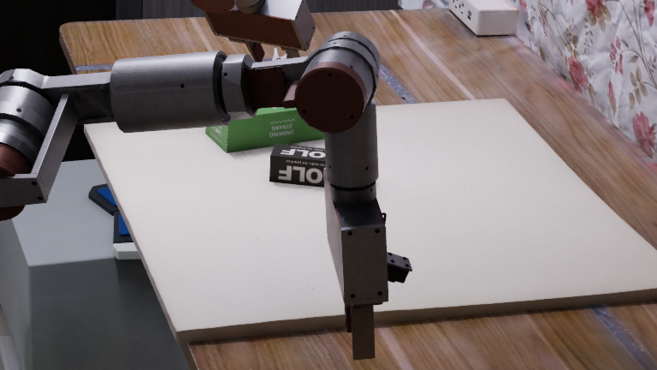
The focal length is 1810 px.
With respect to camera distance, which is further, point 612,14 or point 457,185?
point 612,14

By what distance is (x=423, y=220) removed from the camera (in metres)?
2.255

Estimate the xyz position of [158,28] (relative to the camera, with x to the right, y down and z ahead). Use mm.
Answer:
(-274, -252, 2913)

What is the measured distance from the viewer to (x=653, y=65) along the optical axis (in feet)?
8.110

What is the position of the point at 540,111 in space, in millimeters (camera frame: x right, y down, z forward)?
(311, -108, 2657)

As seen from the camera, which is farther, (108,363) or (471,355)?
(108,363)

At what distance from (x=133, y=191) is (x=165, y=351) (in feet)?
4.276

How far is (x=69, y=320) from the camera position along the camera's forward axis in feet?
11.344

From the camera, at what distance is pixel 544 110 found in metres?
2.661

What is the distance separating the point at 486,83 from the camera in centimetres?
275.5

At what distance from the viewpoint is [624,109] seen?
258.6cm

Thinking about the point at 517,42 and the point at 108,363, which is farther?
the point at 108,363

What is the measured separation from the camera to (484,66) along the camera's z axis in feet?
9.269

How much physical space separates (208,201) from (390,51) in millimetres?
681

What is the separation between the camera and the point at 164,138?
245.8 cm

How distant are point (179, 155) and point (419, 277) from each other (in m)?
0.450

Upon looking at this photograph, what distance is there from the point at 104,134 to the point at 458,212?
1.682 ft

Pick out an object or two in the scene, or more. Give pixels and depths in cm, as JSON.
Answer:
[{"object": "black packet", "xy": [281, 166], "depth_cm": 233.1}]
